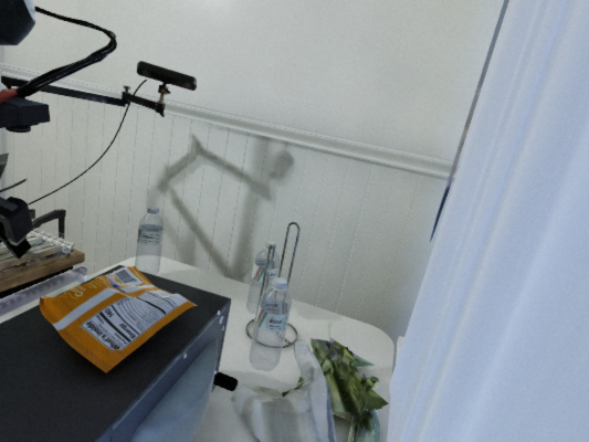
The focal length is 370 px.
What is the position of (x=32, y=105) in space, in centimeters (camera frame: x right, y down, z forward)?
(-29.5, -13.0, 42.9)

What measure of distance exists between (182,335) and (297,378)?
35.4 centimetres

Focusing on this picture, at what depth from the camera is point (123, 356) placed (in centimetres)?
41.7

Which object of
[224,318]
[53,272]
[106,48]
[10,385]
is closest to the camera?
[10,385]

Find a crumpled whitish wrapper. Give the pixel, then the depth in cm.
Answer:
[258,403], 62.5 cm

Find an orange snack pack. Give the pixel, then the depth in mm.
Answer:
[105,333], 434 mm

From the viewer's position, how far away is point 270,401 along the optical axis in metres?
0.63

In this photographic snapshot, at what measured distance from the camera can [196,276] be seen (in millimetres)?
1097

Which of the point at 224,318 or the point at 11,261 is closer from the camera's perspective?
the point at 224,318

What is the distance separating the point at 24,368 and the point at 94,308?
0.279ft

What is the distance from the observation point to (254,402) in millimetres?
628

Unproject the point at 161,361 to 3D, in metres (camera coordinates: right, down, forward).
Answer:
(-0.153, 0.163, 0.435)

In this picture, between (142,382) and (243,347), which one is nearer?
(142,382)

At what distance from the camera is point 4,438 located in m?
0.31

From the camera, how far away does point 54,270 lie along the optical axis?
993 mm

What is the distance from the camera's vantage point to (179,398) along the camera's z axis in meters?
0.46

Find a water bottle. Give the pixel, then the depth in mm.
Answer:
(144, 260), 1011 mm

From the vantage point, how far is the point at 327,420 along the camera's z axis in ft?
1.80

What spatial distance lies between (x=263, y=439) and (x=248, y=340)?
0.899ft

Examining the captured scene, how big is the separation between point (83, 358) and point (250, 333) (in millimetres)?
492
